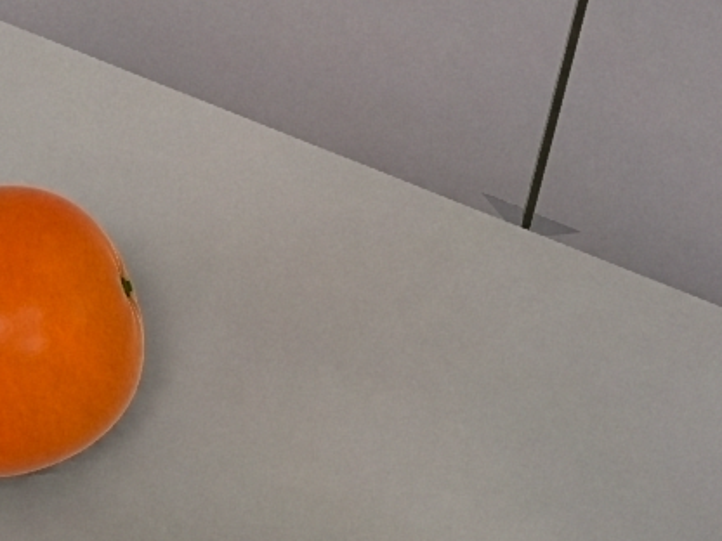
1. how far behind the spot at 195,533, depth-wise, is the spot at 386,228? Use cm. Just the number.
11.7
2. What distance separates the spot at 282,6 from the camera? Use cm. Just the number.
63.6
3. From this vantage point, how far off is the spot at 164,99? Use cm. Just the number.
66.0
4. Give the depth of the spot at 386,267 relative to the camera. Use cm. Just the number.
60.2
5. How far does the camera sit from the spot at 387,293? Use cm. Just the number.
59.2
